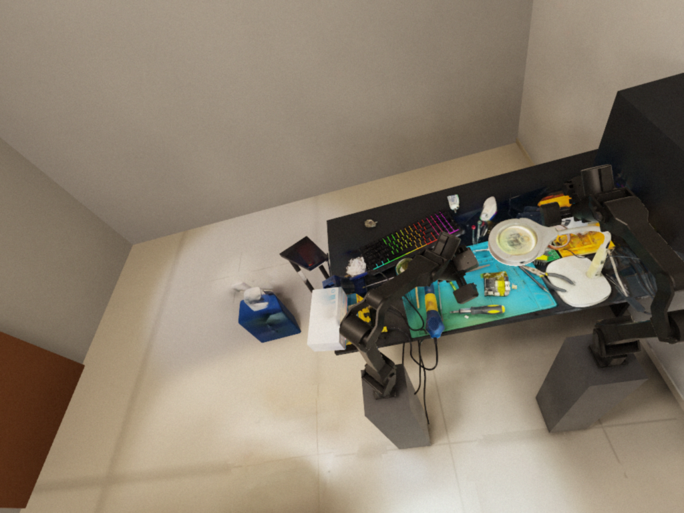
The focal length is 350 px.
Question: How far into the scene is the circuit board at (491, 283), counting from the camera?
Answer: 116.5 centimeters

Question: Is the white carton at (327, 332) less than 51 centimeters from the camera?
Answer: nope

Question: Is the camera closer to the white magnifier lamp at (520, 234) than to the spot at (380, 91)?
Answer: yep

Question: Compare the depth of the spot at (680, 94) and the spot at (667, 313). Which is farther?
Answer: the spot at (680, 94)

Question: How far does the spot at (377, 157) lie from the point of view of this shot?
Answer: 248.3 centimeters

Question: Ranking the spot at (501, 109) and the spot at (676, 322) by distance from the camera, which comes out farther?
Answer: the spot at (501, 109)

